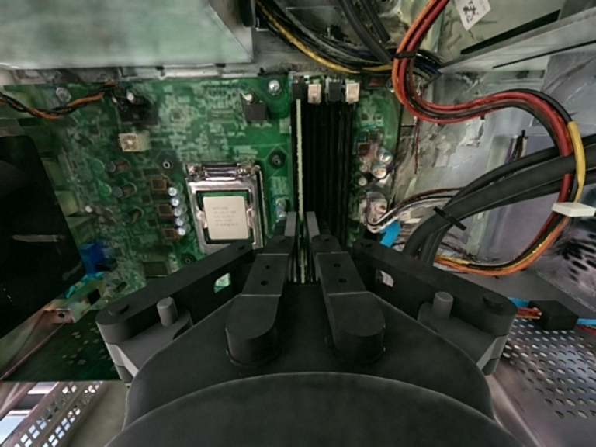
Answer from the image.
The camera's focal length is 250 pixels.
**left or right for the processor**
left

**Robot self-check: advance 6 cm in gripper direction; still short of the processor?**
no

**Find the gripper-frame vertical offset from the pointing axis to the processor.**
up 0.6 cm

